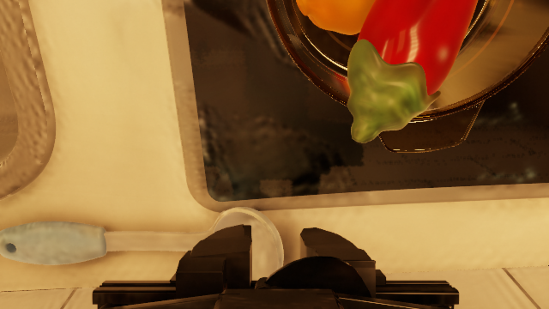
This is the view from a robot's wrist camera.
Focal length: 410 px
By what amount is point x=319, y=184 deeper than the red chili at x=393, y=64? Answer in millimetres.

About 73 mm

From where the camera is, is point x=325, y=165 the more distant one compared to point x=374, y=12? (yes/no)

Yes

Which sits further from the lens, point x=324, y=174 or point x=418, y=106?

Point x=324, y=174

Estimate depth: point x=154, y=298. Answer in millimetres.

About 111 mm

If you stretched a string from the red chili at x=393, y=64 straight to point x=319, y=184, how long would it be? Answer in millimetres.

About 81 mm

